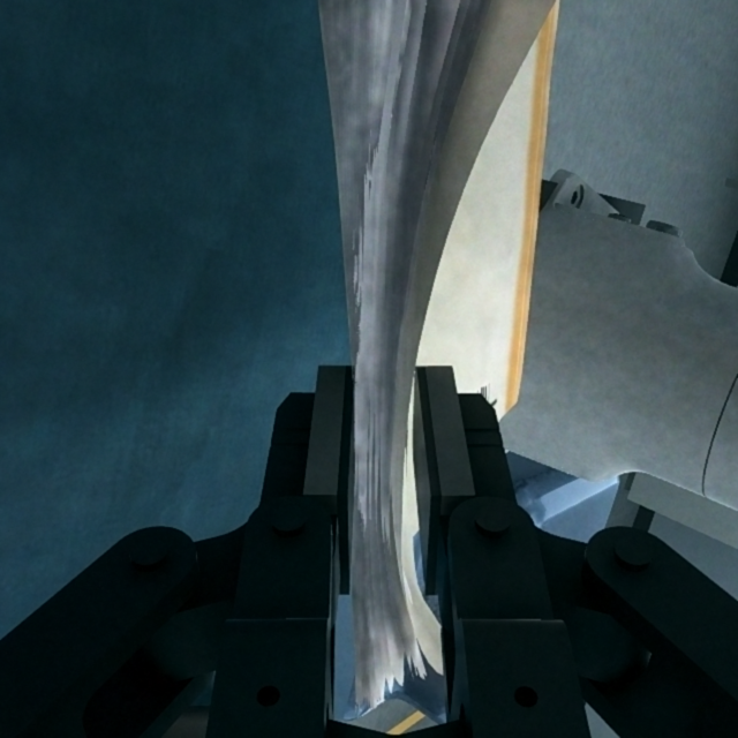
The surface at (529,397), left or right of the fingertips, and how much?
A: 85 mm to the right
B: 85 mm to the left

A: 85 mm to the right

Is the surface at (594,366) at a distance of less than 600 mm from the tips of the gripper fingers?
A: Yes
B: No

A: Yes

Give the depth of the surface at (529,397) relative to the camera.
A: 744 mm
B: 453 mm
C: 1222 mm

B: 453 mm

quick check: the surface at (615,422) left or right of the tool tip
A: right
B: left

A: right

